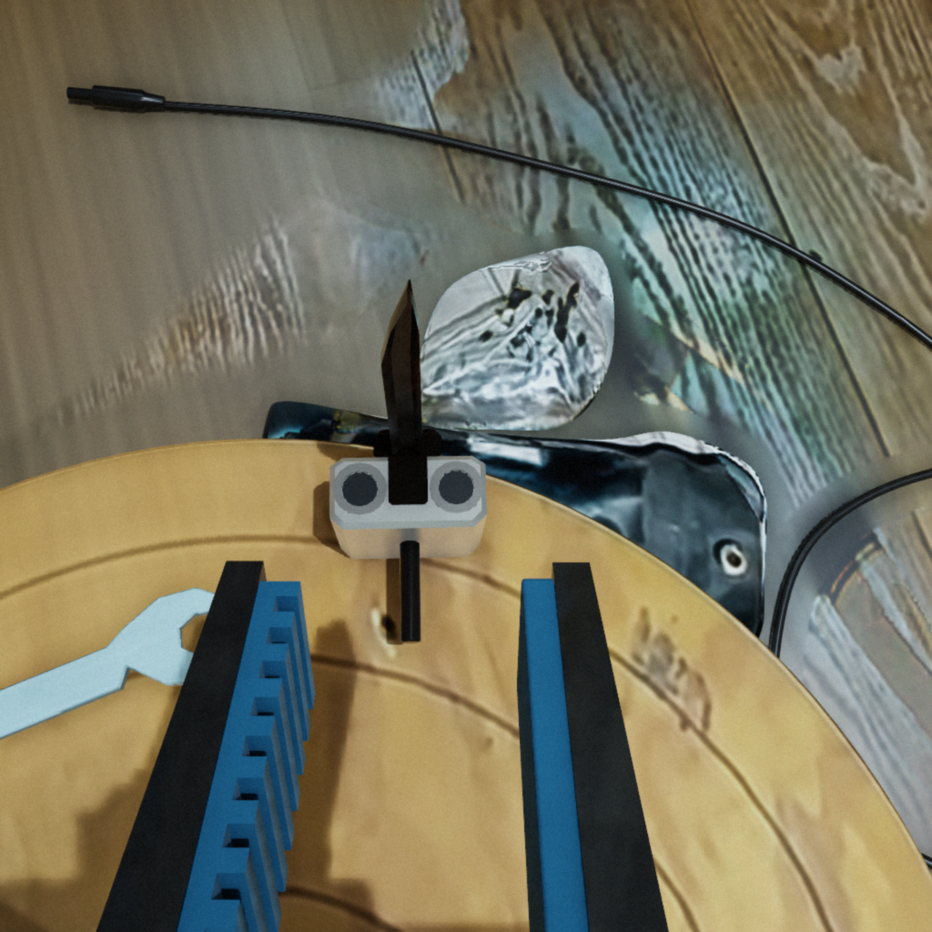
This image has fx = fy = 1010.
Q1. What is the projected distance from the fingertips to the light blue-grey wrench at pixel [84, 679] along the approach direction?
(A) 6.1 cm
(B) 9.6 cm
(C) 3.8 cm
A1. B

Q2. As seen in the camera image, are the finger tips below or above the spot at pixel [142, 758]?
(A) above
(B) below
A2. A

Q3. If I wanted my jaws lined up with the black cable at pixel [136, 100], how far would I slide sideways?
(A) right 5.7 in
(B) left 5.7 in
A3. B

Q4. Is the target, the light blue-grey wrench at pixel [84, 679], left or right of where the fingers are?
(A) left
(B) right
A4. A

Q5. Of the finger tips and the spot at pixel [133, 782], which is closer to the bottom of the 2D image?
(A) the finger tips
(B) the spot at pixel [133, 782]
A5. B

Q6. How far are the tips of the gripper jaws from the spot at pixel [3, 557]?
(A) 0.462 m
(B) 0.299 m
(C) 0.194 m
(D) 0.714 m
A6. C

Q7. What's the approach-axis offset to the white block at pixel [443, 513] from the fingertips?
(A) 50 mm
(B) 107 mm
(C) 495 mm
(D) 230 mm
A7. B

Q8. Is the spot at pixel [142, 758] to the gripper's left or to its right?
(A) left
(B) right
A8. A

